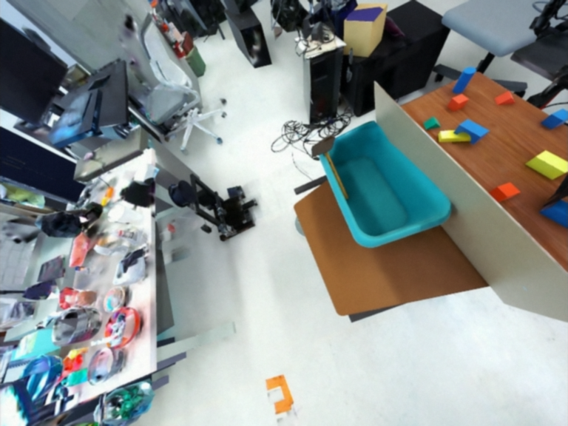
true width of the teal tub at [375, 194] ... 246 millimeters
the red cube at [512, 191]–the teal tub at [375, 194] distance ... 313 millimeters
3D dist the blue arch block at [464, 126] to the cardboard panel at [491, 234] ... 313 millimeters
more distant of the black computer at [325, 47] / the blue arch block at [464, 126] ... The black computer
